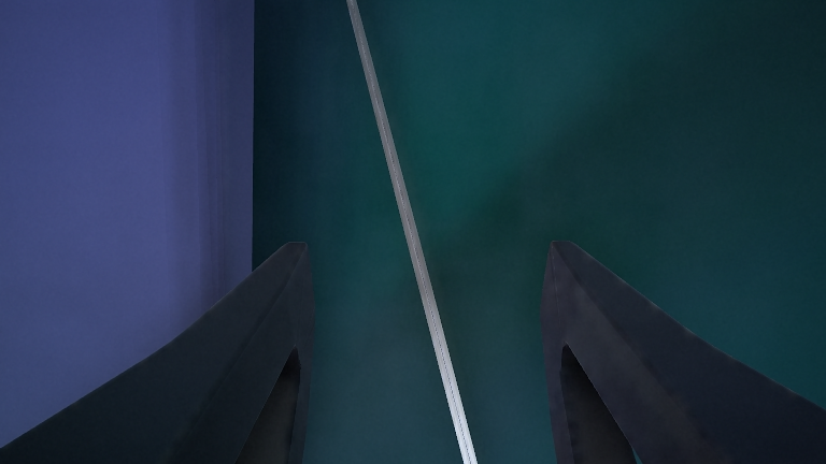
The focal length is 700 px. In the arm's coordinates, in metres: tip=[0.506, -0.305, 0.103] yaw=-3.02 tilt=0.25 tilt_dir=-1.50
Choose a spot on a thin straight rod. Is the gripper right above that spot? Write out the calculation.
Thin straight rod: at (372, 75)
Going straight down, the gripper lands at: (425, 241)
Error right in the image ~ -0.008 m
Error up in the image ~ 0.027 m
Image right, in the arm's axes = (cos(yaw), sin(yaw)) = (cos(-3.02), sin(-3.02)) = (-0.993, -0.121)
Image up, in the arm's axes = (-sin(yaw), cos(yaw)) = (0.121, -0.993)
Move = error right * image right + error up * image up = -0.008 * (-0.993, -0.121) + 0.027 * (0.121, -0.993) = (0.011, -0.026) m
Target = tip + move = (0.506, -0.305) + (0.011, -0.026) = (0.517, -0.331) m
Length of the move = sqrt(0.011**2 + (-0.026)**2) = 0.028 m
Lined up (within 0.02 m)? 0.028 >= 0.02, so no
